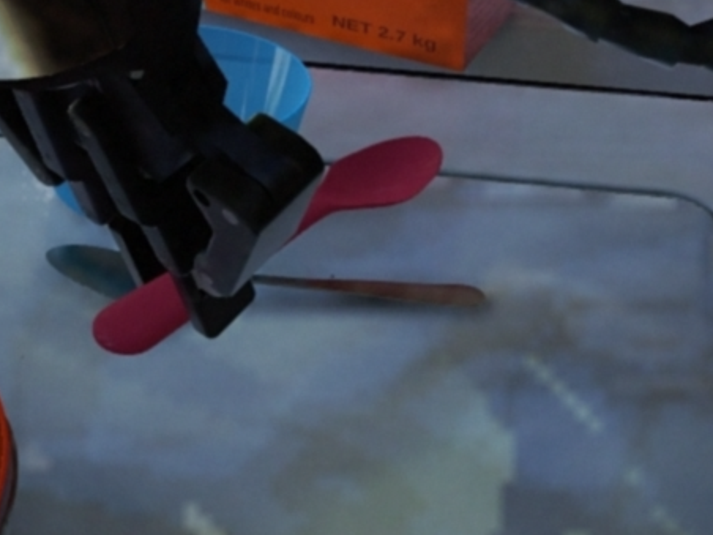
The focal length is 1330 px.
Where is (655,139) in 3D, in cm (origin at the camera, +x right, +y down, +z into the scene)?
(13.7, -5.9, 61.5)

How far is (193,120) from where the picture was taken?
0.314 meters

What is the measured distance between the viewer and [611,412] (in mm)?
461

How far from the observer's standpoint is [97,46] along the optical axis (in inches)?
11.36

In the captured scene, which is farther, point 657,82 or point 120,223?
point 657,82

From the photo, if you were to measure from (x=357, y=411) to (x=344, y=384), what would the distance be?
0.014 m

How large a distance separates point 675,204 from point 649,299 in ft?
0.240

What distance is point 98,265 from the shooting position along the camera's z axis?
493 millimetres

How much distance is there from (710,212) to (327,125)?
174mm

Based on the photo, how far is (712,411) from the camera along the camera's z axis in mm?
469

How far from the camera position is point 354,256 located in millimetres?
524

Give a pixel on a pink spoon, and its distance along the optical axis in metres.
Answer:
(355, 183), 0.476 metres

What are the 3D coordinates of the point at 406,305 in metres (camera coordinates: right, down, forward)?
(0.019, 0.014, 0.499)

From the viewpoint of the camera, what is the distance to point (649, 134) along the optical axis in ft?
2.029

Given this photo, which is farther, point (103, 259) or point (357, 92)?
point (357, 92)

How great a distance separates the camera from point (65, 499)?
16.15 inches

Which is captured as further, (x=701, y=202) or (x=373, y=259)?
(x=701, y=202)

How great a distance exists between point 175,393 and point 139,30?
0.185m
